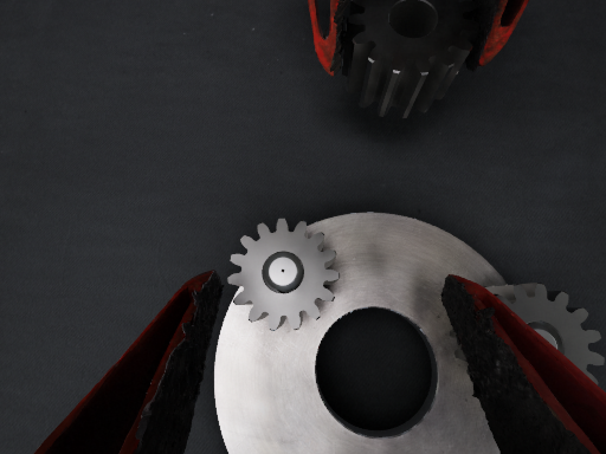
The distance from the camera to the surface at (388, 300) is 141 millimeters.
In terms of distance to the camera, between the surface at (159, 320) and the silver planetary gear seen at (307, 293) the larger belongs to the silver planetary gear seen at (307, 293).
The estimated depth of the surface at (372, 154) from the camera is 165 millimeters.
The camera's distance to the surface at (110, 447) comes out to 60 millimeters.
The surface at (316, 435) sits 130 millimeters from the camera.
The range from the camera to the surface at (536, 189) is 158 millimeters.
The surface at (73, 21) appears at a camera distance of 192 millimeters.
